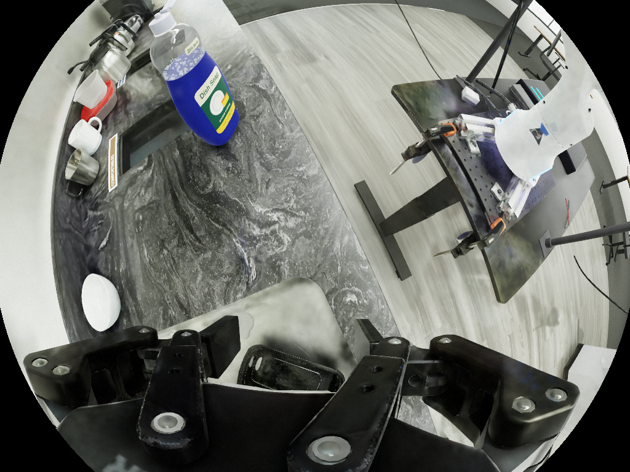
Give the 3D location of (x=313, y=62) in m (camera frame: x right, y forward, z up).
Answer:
(-0.013, 1.439, 1.418)

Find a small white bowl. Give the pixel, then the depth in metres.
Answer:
(101, 316), 0.302 metres

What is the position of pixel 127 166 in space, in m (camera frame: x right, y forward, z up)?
(-0.472, 0.399, 0.175)

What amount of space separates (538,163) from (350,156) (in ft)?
3.641

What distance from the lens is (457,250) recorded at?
0.457 metres

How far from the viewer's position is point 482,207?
399 millimetres

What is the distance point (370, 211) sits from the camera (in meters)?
1.197

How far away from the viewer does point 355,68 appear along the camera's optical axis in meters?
1.434

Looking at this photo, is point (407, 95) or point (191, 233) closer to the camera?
point (191, 233)

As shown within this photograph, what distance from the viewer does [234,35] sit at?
43.7cm

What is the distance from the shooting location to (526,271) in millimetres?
383

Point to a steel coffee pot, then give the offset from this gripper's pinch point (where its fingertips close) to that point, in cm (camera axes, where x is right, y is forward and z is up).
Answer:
(127, 67), offset (-65.0, 29.8, 64.9)

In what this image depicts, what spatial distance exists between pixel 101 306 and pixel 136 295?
127mm

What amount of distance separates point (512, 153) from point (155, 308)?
783 millimetres

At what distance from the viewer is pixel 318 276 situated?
0.342 m

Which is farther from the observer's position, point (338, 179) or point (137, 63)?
point (338, 179)

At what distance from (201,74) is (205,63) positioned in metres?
0.017

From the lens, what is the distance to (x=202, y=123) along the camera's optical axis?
28.4 centimetres

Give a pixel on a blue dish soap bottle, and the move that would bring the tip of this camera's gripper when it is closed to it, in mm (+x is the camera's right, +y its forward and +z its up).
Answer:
(176, 48), offset (-149, 36, 274)

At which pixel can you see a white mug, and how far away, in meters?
(83, 136), 0.314 meters

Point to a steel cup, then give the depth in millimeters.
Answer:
(80, 165), 302 millimeters

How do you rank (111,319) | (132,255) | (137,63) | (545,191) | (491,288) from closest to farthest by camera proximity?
(111,319), (132,255), (545,191), (137,63), (491,288)
